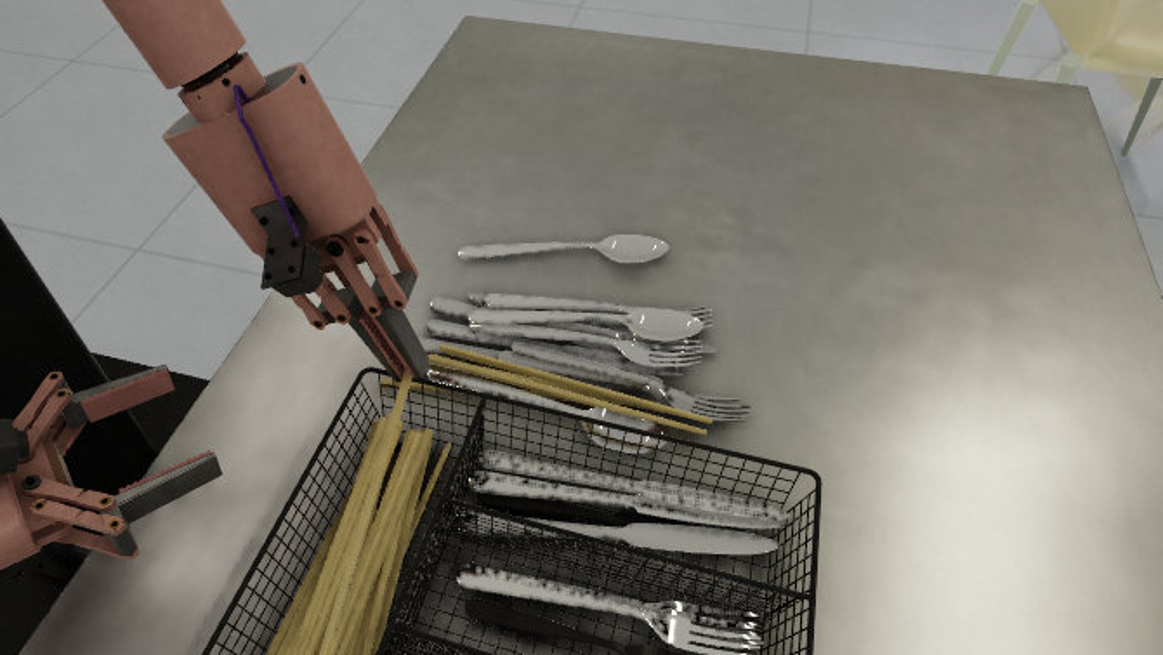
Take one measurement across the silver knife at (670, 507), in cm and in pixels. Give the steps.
True size ≈ 21.5 cm
Opposite edges: (469, 480), (785, 523)
Size in the image = √((785 - 469)² + (523 - 480)²) = 319 px
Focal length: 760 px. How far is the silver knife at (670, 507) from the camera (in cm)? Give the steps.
Depth = focal length × true size / size in the image = 760 × 21.5 / 319 = 51.2 cm
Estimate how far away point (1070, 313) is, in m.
0.640
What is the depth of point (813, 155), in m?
0.794
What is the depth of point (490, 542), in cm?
51.9
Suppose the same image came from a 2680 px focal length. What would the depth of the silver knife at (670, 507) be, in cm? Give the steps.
Depth = focal length × true size / size in the image = 2680 × 21.5 / 319 = 180.6 cm
